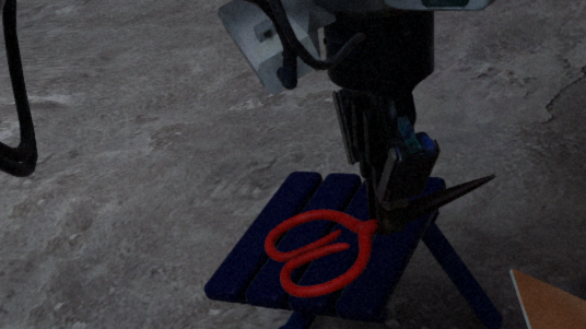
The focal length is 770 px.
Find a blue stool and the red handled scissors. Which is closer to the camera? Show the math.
Blue stool: at (353, 302), depth: about 74.3 cm
Red handled scissors: at (309, 250), depth: about 61.3 cm
Compare the depths: 61.3 < 74.3
Closer to the camera: red handled scissors
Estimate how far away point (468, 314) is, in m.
1.042
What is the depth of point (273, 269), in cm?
81.7
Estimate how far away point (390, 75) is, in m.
0.509
